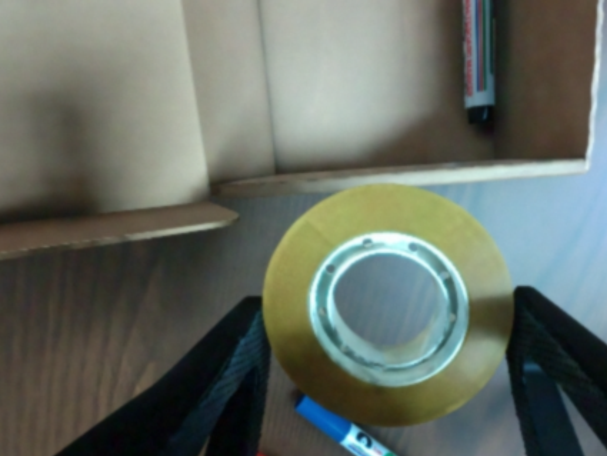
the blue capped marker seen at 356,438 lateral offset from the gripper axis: Left 0.3 in
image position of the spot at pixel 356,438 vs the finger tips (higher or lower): Lower
